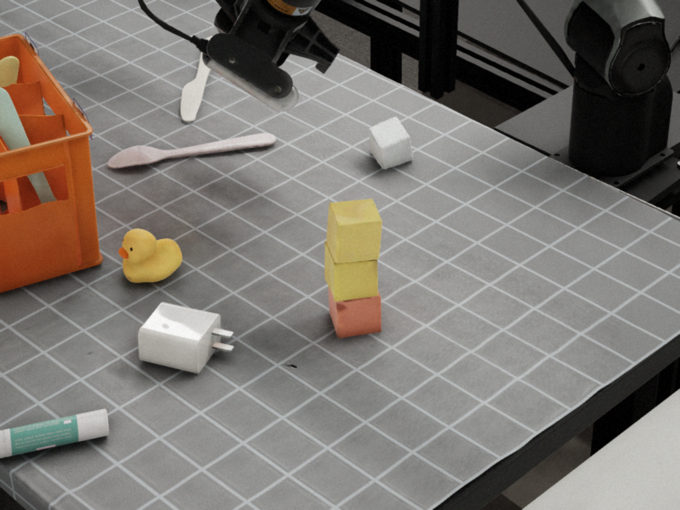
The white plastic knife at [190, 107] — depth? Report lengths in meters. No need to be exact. Measured from the camera, the white plastic knife at [190, 107] is 1.5 m away.
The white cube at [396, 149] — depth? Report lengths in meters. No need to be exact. Measured from the camera, the white cube at [396, 149] is 1.4 m away.
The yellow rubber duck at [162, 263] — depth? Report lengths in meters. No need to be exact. Measured from the camera, the yellow rubber duck at [162, 263] is 1.3 m away.
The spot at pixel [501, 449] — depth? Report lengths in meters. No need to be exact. Measured from the camera, the spot at pixel [501, 449] is 1.1 m away.
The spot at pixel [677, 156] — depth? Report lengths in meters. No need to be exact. Measured from the camera, the spot at pixel [677, 156] is 1.5 m away.
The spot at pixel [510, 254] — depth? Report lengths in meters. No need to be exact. Measured from the camera, the spot at pixel [510, 254] is 1.3 m away.
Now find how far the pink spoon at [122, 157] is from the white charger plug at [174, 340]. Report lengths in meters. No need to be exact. A string stretched from the white charger plug at [174, 340] to the pink spoon at [122, 157] would measure 0.3 m.
